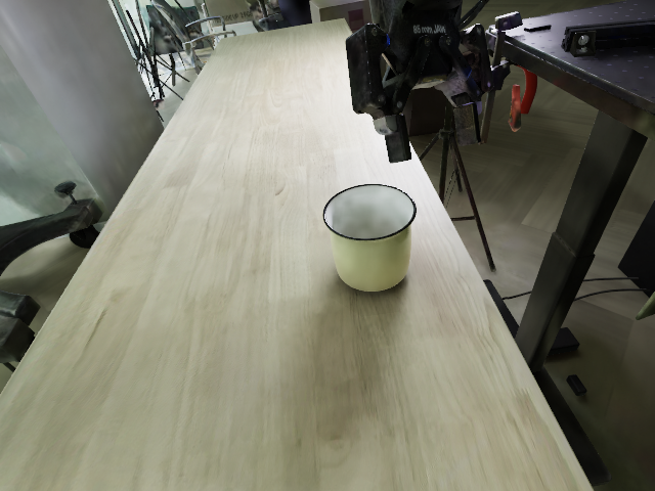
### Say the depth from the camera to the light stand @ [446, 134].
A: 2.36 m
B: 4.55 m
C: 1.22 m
C

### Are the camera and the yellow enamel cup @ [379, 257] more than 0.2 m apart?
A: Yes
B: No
A

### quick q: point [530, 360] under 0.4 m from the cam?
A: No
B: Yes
A

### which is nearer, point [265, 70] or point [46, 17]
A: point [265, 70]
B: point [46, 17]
A

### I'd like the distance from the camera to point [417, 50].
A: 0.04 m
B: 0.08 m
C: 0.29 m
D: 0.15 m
C

